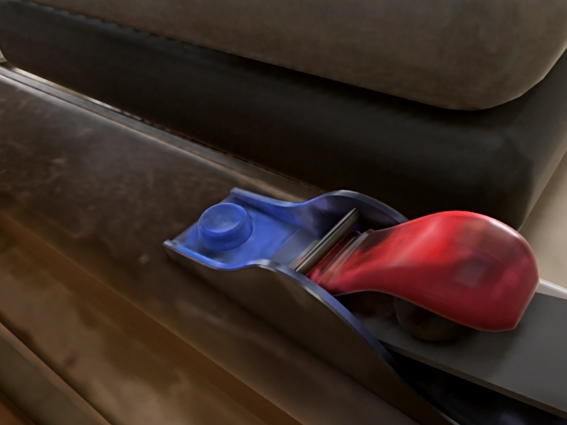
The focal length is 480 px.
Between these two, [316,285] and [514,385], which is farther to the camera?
[316,285]

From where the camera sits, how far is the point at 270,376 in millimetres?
161

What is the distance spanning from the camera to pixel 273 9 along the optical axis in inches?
8.92

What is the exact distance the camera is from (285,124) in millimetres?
262

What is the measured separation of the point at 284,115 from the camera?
26.0 centimetres

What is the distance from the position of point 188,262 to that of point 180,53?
6.70 inches

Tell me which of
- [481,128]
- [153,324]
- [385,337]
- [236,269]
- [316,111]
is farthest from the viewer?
[316,111]

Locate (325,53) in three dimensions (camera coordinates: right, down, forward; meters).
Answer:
(0.019, -0.074, 0.224)

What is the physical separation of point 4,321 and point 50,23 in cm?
27.0

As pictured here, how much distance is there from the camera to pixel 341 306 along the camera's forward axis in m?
0.138

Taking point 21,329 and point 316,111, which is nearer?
point 21,329

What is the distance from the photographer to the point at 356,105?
0.240 m

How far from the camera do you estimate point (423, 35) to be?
18.6 cm

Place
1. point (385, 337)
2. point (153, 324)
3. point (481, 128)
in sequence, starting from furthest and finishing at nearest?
1. point (481, 128)
2. point (153, 324)
3. point (385, 337)

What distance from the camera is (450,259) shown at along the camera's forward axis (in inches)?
4.57

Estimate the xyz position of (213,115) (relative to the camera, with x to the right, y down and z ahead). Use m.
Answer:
(-0.043, -0.060, 0.297)

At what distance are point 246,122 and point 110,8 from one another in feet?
0.418

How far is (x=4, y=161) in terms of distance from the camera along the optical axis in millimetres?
277

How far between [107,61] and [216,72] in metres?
0.105

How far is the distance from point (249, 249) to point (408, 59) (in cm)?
10.2

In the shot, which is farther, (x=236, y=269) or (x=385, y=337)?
(x=236, y=269)

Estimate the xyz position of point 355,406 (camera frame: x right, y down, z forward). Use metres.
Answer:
(0.022, 0.060, 0.150)
